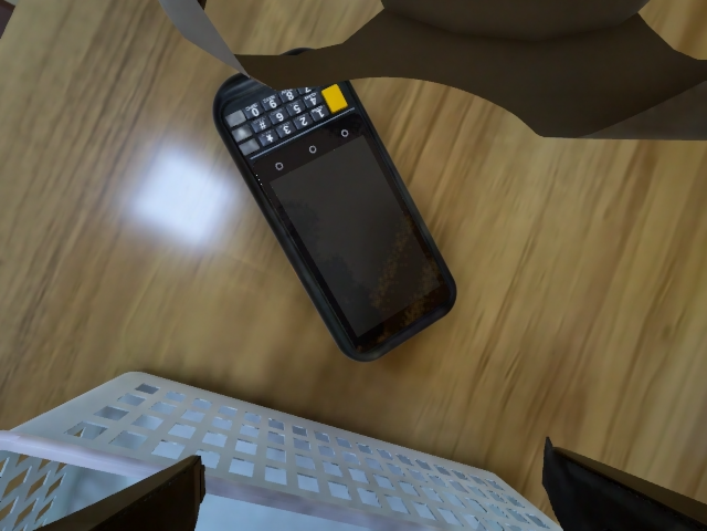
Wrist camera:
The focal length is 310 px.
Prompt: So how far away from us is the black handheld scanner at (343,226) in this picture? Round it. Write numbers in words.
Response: fifteen centimetres

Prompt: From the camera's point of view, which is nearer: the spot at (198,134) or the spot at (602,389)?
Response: the spot at (198,134)

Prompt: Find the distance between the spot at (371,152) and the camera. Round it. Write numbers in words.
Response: sixteen centimetres

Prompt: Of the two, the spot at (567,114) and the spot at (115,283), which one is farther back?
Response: the spot at (115,283)

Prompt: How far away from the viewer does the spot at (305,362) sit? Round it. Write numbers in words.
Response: eighteen centimetres

